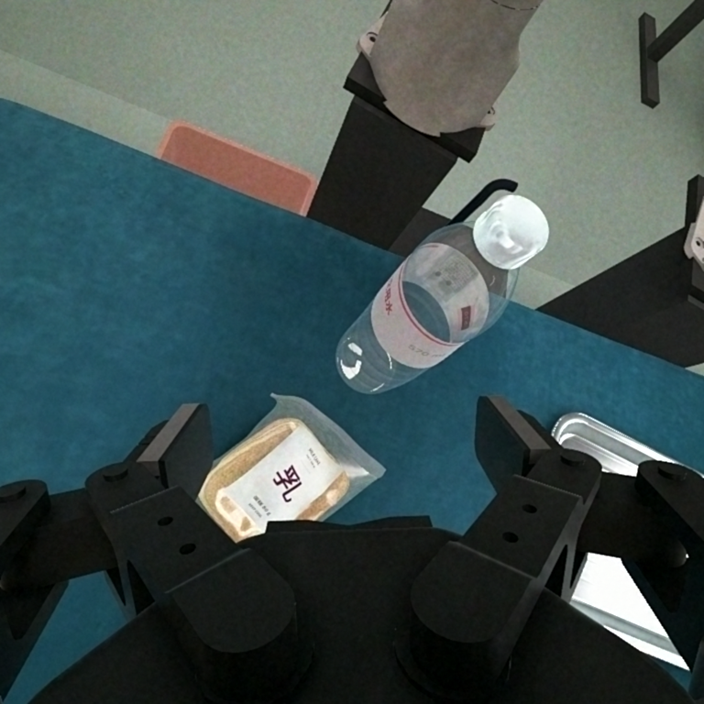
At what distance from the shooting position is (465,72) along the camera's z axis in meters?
0.461

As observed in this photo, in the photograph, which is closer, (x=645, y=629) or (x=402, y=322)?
(x=402, y=322)

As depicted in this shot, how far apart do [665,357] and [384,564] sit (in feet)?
2.651

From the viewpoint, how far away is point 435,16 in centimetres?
42.9

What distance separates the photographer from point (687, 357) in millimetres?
699

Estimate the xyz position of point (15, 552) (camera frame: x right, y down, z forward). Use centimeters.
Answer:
(-6.1, 3.6, 8.2)

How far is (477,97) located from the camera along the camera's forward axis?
49.5cm

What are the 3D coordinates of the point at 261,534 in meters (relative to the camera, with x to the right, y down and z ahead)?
(-0.016, 0.033, 0.082)

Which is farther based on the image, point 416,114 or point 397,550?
point 416,114

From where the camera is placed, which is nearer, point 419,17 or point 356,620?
point 356,620

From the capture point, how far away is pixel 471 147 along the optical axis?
530 mm

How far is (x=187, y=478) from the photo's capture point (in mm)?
122

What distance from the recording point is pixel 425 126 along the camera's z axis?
0.513 metres

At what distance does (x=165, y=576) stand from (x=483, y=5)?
1.638 ft

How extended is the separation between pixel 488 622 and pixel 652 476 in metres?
0.063

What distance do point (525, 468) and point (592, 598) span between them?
0.413 m

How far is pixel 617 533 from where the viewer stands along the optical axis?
97 millimetres
